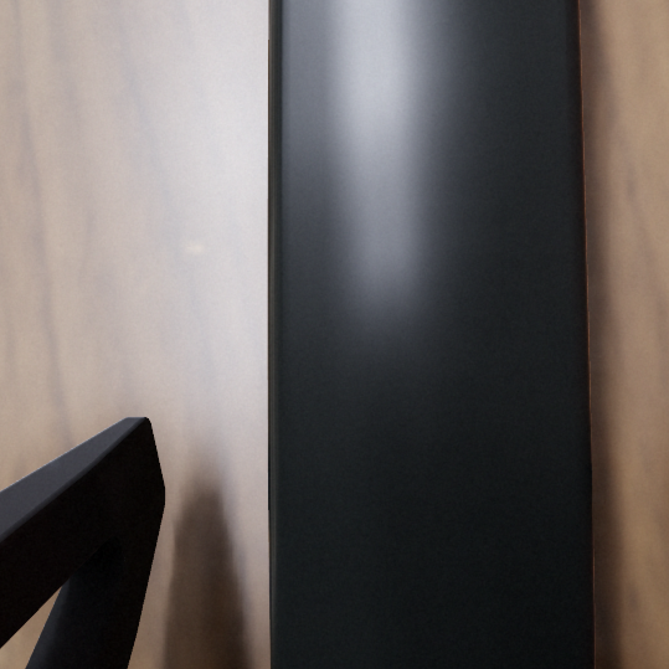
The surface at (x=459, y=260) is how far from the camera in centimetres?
Estimated at 7.6 centimetres.

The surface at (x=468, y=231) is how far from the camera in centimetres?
Estimated at 7.6 centimetres.

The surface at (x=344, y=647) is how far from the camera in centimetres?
Estimated at 8.2 centimetres.

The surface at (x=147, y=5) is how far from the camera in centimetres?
Estimated at 13.8 centimetres.

